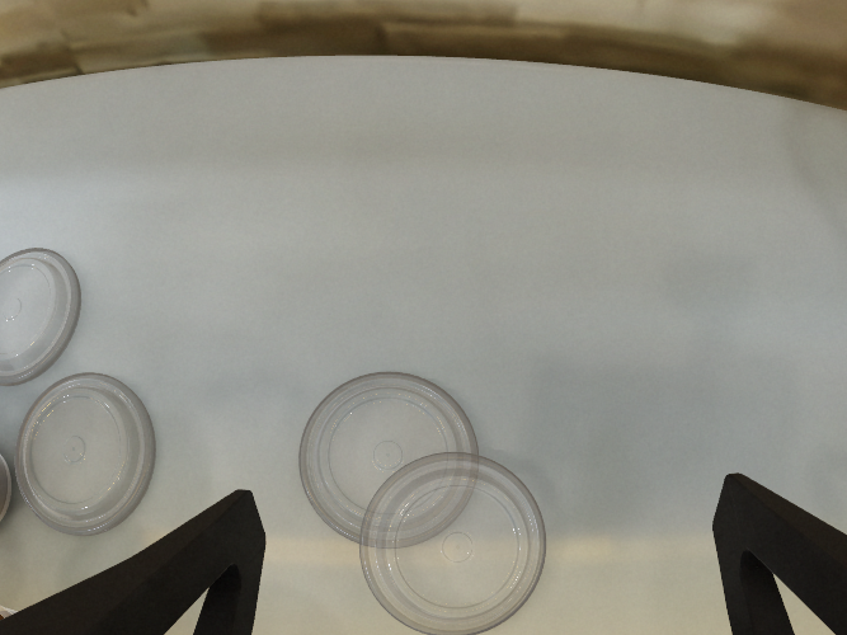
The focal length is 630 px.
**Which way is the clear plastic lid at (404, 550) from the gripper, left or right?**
left

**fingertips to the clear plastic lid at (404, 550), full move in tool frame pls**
left: 3.5 cm, down: 14.1 cm, forward: 12.0 cm

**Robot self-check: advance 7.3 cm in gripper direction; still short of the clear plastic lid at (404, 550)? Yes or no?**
yes

